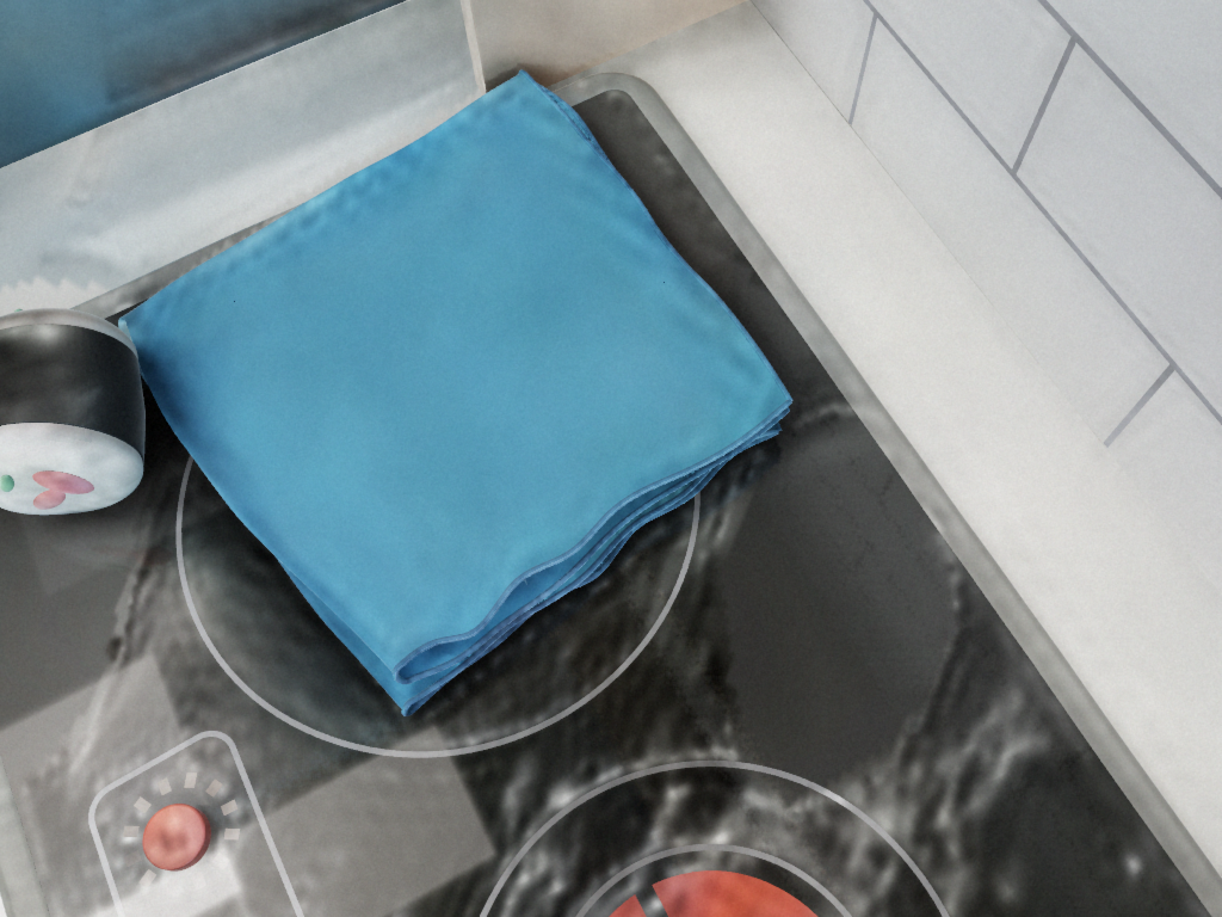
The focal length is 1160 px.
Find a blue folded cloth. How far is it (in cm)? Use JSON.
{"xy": [362, 392], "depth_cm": 24.0}
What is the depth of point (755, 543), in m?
0.234
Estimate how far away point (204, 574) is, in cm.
23.5
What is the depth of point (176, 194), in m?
0.279
